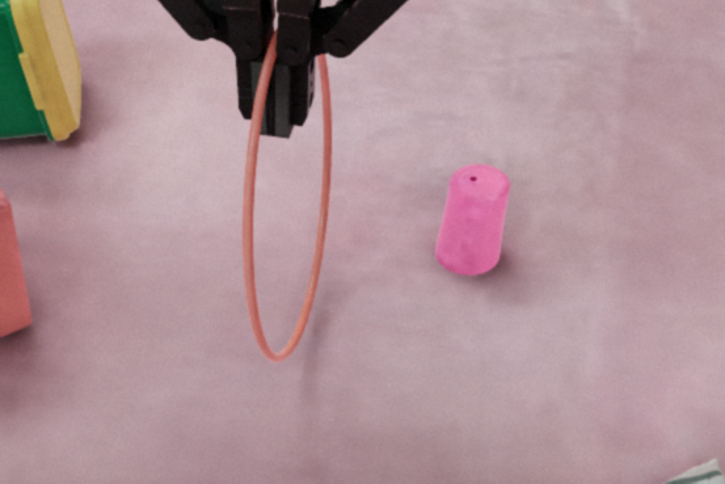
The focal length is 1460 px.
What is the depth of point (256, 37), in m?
0.547
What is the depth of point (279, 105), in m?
0.567
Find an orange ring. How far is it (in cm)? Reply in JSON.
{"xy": [323, 59], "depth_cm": 64.5}
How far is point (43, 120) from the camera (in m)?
0.731
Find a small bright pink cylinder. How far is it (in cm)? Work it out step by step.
Location: (477, 218)
Opposite edges: (463, 275), (482, 164)
Span in the image = sqrt((482 - 463)^2 + (275 - 164)^2) = 113 px
Physical span: about 5.3 cm
Distance = focal length * physical span / span in the image = 1460 * 5.3 / 113 = 68.5 cm
